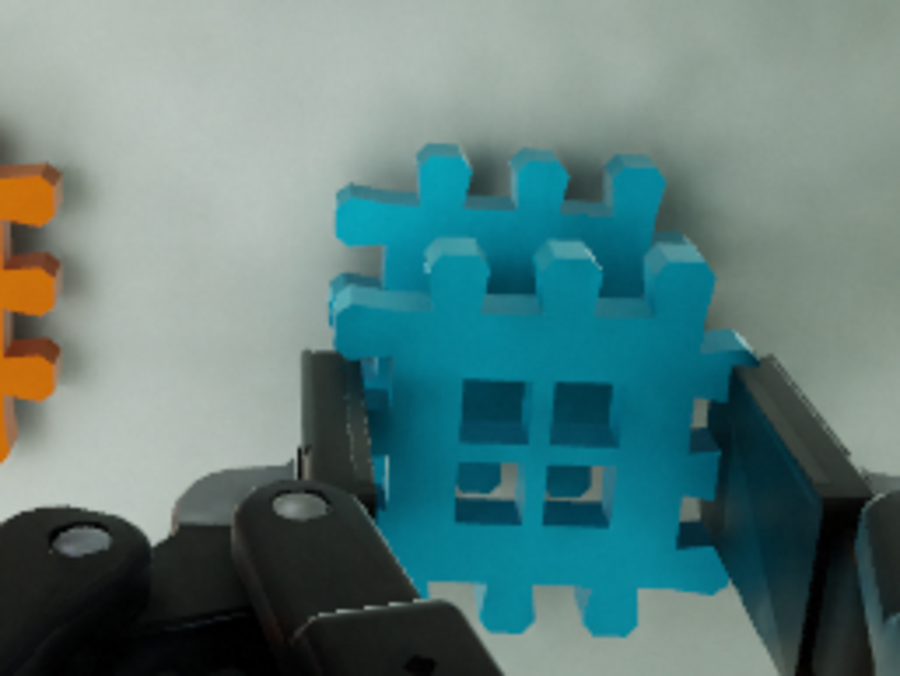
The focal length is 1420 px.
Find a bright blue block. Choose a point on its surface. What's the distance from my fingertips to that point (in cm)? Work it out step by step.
Where the fingertips would meet: at (528, 424), depth ≈ 17.0 cm
Bright blue block: at (425, 352), depth ≈ 16.0 cm
Ahead = object depth − fingertip depth = 16.0 − 17.0 = -1.0 cm
Right of the fingertips ≈ -1.3 cm
Down from the fingertips ≈ -0.9 cm
Total distance = √(ahead² + right² + down²) = √((-1.0)² + (-1.3)² + (-0.9)²) = 1.9 cm
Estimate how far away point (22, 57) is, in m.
0.182
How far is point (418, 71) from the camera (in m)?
0.183
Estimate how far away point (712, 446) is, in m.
0.164
